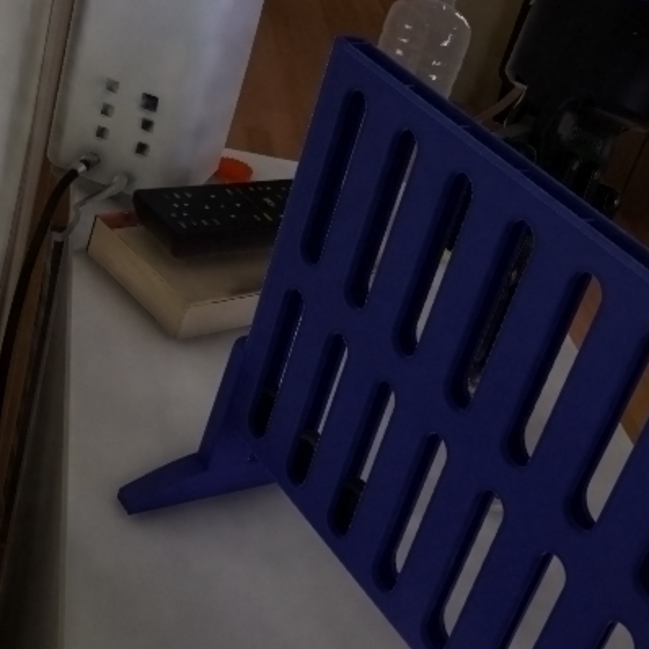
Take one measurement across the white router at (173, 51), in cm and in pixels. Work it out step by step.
Real size ~ 12.4 cm
Opposite edges: (70, 25), (245, 70)
Size in the image = sqrt((245 - 70)**2 + (70 - 25)**2) = 181 px
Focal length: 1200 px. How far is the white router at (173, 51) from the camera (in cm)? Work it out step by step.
Distance from the camera = focal length * real size / size in the image = 1200 * 12.4 / 181 = 82.2 cm
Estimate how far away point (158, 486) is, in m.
0.58
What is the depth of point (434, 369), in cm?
46.1
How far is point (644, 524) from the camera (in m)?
0.39
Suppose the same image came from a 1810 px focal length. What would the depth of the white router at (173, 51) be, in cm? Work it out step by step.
Distance from the camera = focal length * real size / size in the image = 1810 * 12.4 / 181 = 124.0 cm
